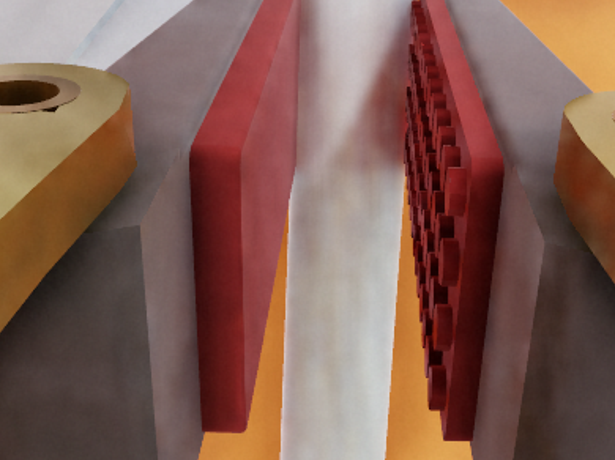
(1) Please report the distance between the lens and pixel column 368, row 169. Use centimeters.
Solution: In this image, the depth of pixel column 368, row 169 is roughly 10.3cm.
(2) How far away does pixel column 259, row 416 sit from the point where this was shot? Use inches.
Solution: Relative to the camera, pixel column 259, row 416 sits at a depth of 6.1in.
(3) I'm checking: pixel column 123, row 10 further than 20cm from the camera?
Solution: No
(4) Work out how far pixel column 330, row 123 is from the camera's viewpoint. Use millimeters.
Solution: The camera sees pixel column 330, row 123 at a depth of 102mm.
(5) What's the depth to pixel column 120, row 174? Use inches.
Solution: Pixel column 120, row 174 lies at roughly 1.7in from the camera.
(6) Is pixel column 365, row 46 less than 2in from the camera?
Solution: No
